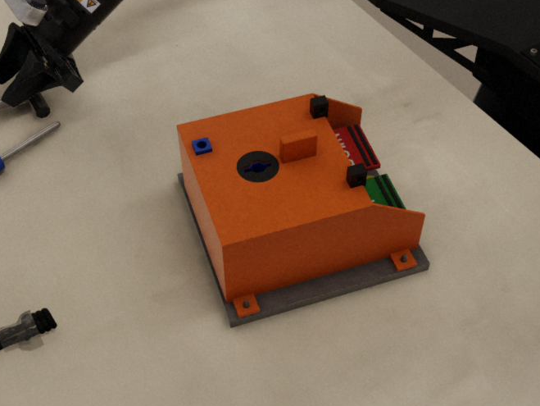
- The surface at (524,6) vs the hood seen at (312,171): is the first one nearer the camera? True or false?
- false
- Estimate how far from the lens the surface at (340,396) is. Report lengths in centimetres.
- 74.0cm
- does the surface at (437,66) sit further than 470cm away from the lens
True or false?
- false
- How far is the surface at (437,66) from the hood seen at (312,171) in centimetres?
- 150.3cm
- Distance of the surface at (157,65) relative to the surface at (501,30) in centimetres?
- 45.6cm
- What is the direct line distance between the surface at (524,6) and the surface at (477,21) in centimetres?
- 7.6cm
